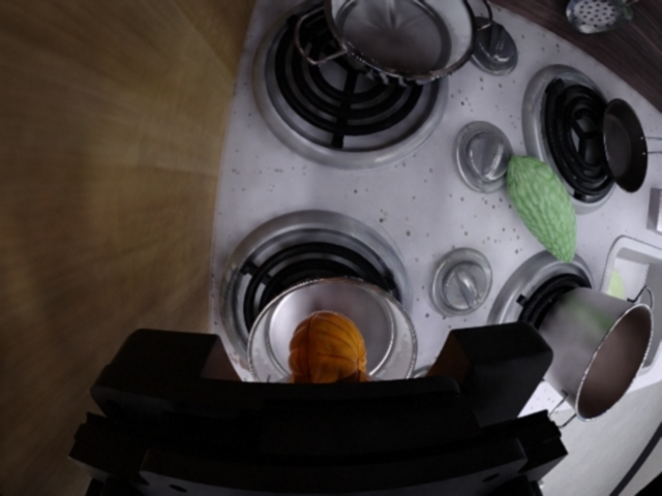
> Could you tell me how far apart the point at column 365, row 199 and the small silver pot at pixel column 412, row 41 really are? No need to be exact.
11 cm
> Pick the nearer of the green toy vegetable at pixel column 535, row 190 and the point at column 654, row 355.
The green toy vegetable at pixel column 535, row 190
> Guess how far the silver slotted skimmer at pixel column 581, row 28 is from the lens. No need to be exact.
13 cm
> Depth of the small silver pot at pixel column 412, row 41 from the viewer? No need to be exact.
15 cm
